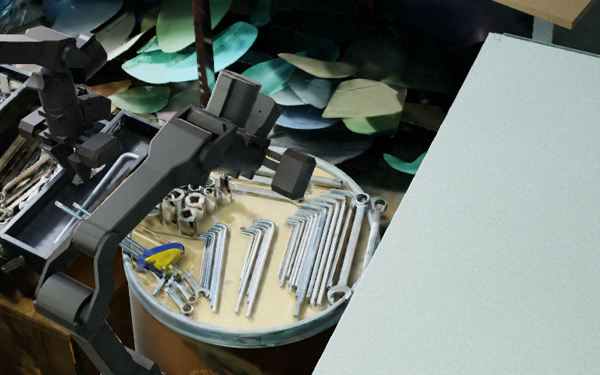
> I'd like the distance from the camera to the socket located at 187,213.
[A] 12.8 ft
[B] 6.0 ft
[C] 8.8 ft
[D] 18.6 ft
C
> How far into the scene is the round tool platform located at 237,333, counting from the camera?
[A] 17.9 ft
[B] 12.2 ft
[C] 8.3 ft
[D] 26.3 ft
C
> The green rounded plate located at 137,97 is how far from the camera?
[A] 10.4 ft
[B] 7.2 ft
A
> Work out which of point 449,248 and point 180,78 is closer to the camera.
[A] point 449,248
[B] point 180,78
A
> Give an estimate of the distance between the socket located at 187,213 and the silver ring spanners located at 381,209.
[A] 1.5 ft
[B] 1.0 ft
B
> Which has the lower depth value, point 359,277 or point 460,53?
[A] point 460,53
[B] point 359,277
B
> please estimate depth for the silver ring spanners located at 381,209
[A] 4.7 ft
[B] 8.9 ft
B
